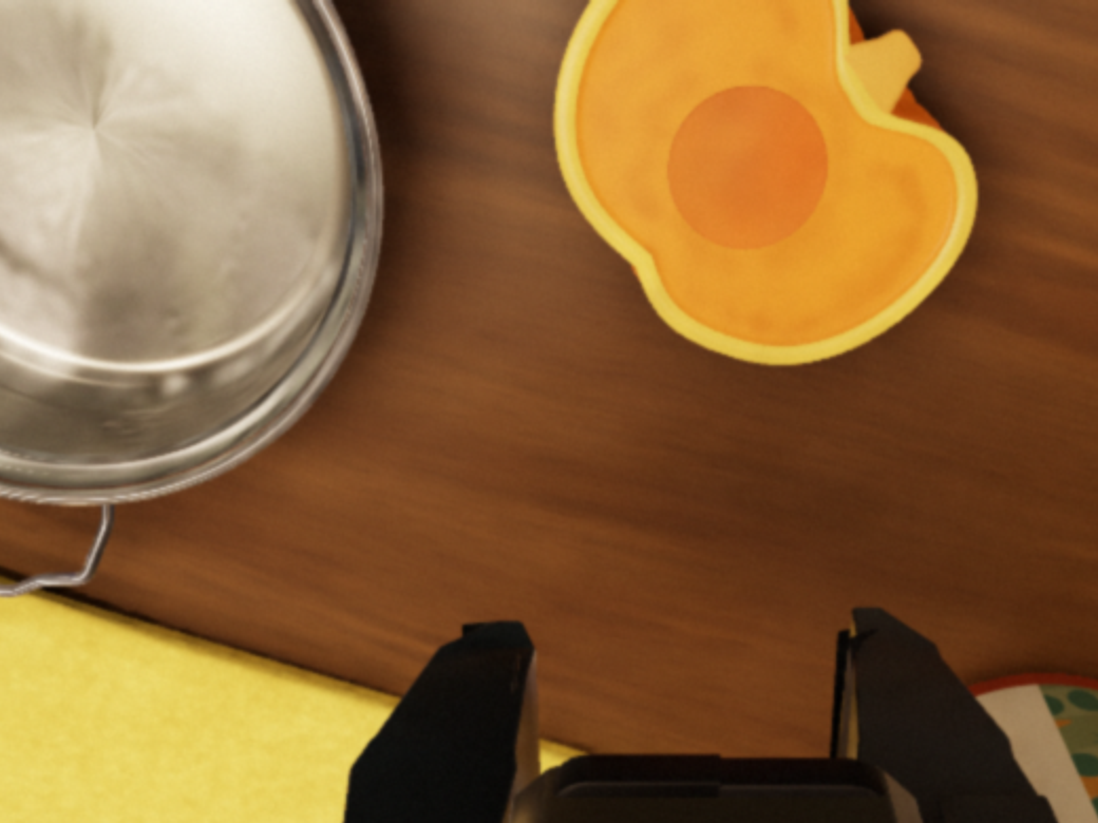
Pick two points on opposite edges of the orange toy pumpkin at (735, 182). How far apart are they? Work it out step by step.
Real size ~ 5.5 cm
Endpoints: (566, 182), (975, 182)
Size in pixels = 975 - 566 = 409 px
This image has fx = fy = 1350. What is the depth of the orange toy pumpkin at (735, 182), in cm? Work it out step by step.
Distance from the camera = focal length * real size / size in pixels = 1350 * 5.5 / 409 = 18.2 cm
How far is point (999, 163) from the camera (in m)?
0.205
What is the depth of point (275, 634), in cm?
24.4
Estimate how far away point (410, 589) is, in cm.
24.0
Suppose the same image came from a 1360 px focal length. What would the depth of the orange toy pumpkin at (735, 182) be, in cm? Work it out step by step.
Distance from the camera = focal length * real size / size in pixels = 1360 * 5.5 / 409 = 18.3 cm
